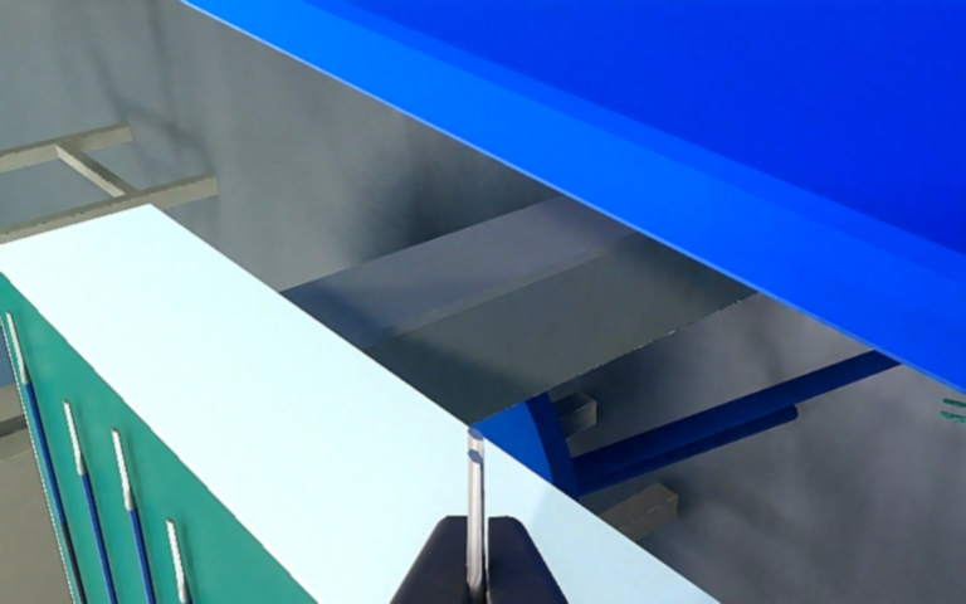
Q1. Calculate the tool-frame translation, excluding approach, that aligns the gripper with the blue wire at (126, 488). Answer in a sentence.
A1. The alignment correction needed for the blue wire at (126, 488) in the gripper's frame is 2.5 in to the left and 1.8 in down.

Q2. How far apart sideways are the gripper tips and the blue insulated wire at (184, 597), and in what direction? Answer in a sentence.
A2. The side offset from the fingertips to the blue insulated wire at (184, 597) works out to 2.0 in to the left.

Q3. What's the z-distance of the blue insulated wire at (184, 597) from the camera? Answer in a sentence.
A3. The blue insulated wire at (184, 597) lies at roughly 7.4 in from the camera.

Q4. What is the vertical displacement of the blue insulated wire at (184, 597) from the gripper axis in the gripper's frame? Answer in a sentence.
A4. The up/down move of the end effector in its own frame that lines it up with the blue insulated wire at (184, 597) is 2.2 in down.

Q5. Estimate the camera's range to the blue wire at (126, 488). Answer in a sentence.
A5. The blue wire at (126, 488) sits 7.8 in from the camera.

